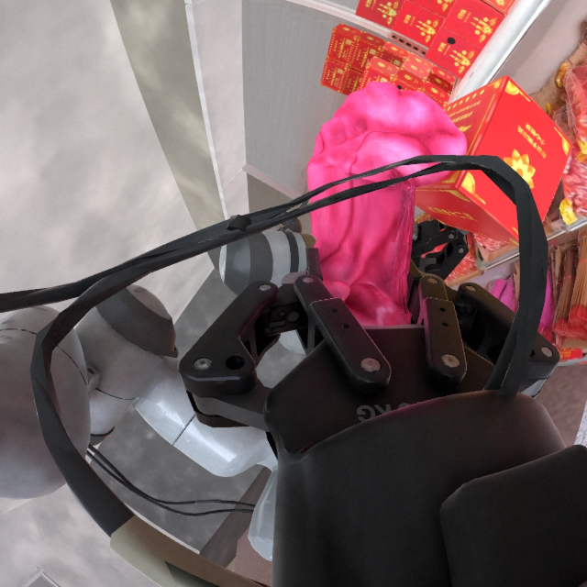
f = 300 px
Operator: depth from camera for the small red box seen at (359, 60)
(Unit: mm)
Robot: 722 mm
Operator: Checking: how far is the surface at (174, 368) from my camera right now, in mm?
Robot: 357 mm
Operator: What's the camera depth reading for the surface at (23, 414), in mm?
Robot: 95 mm
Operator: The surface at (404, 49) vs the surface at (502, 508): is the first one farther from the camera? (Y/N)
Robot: Y
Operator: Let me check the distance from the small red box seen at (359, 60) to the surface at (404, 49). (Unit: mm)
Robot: 145 mm
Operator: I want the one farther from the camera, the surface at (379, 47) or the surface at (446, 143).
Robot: the surface at (379, 47)
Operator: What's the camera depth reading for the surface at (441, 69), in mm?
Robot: 655 mm
